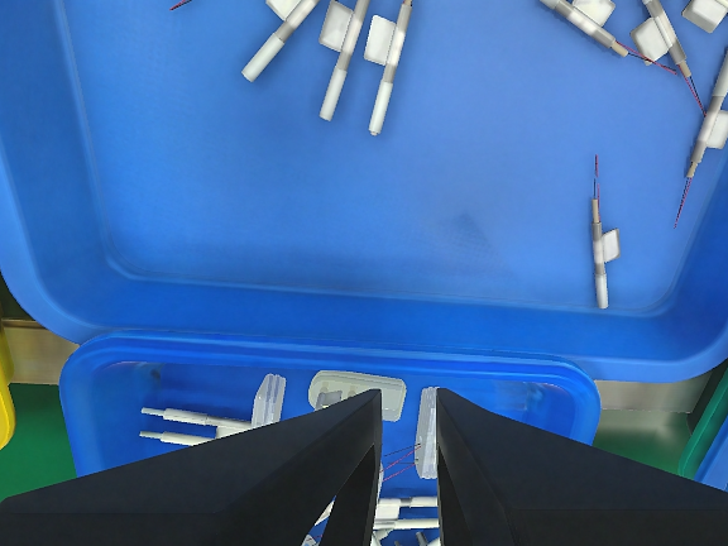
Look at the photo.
<question>Is the arm lined up on the point at <425, 372>, give or take 2 inches? Yes or no?</question>
<answer>Yes</answer>
<question>Does reaching the blue tray @ <142, 200> mean moving the hand left or right?</question>
<answer>Left</answer>
<question>The tagged rod @ <604, 247>, relative to the gripper: left side or right side?</question>
<answer>Right</answer>
